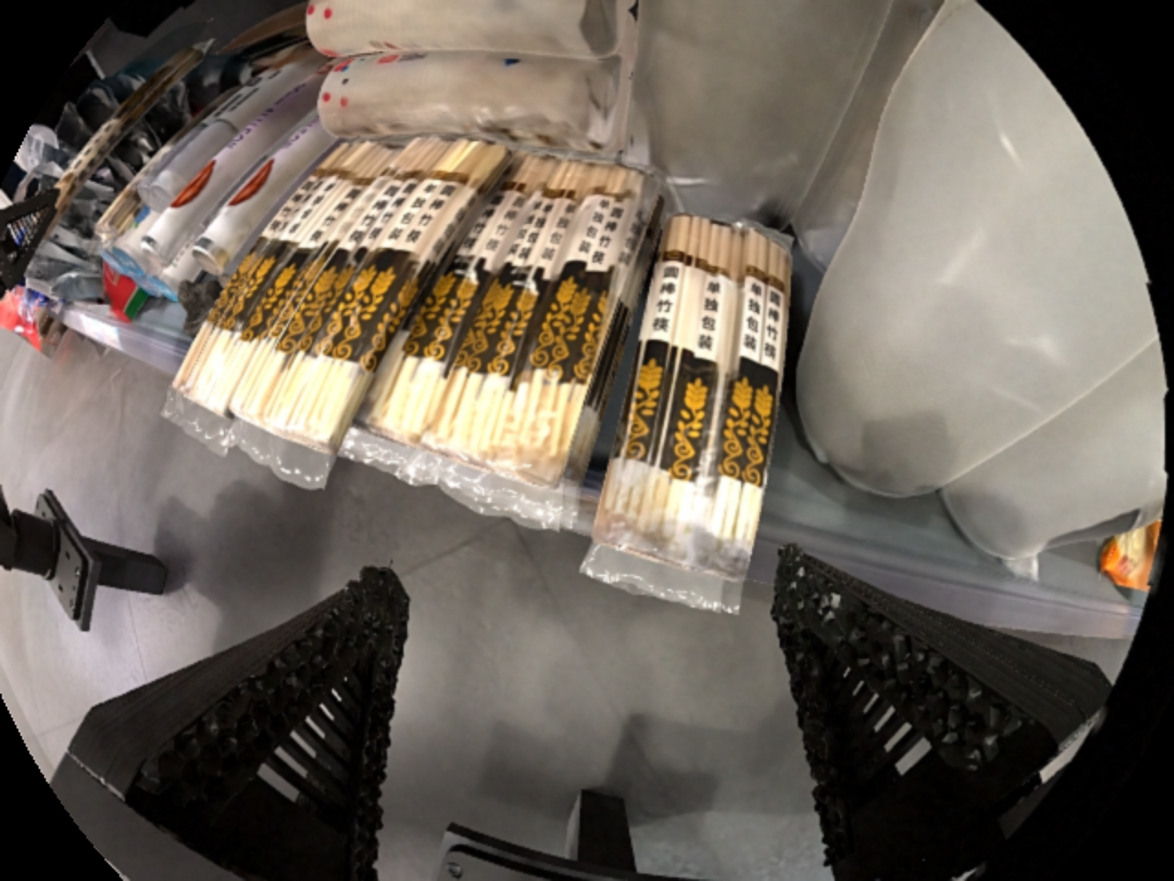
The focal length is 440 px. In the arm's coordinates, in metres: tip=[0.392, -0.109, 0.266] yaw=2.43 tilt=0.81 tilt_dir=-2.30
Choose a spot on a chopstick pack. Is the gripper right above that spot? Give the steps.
Chopstick pack: pixel (323, 347)
Where the gripper would land: (587, 594)
Offset right in the image ≈ -0.123 m
Offset up in the image ≈ 0.110 m
Image right, in the arm's axes = (cos(yaw), sin(yaw)) = (cos(2.43), sin(2.43)) = (-0.757, 0.653)
Image up, in the arm's axes = (-sin(yaw), cos(yaw)) = (-0.653, -0.757)
Move = offset right × image right + offset up × image up = -0.123 × (-0.757, 0.653) + 0.110 × (-0.653, -0.757) = (0.021, -0.164) m
Goal = tip + move = (0.392, -0.109) + (0.021, -0.164) = (0.413, -0.273) m
Distance to move = √(0.021² + (-0.164)²) = 0.165 m
Lined up (within 0.02 m)? 0.165 ≥ 0.02, so no
